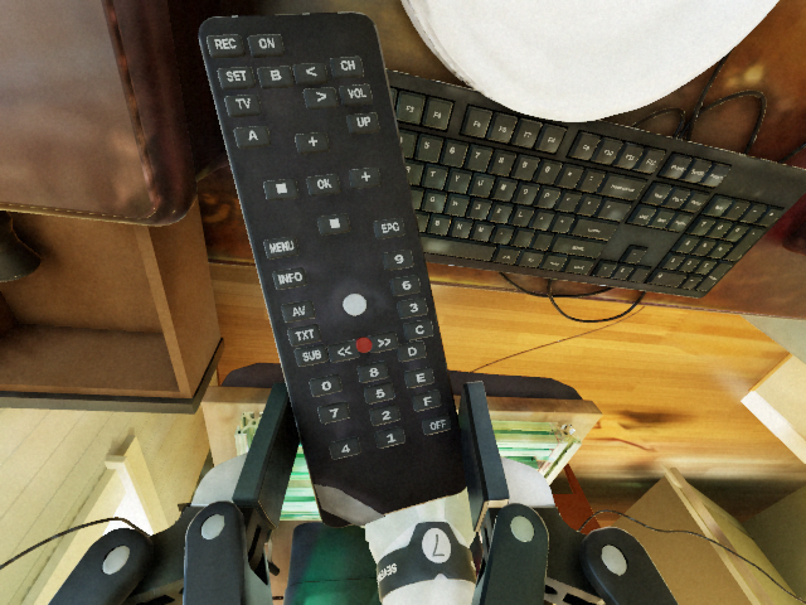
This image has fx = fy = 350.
Check the distance from my fingertips to the keyboard cable at (x=762, y=97).
The gap is 0.378 m.
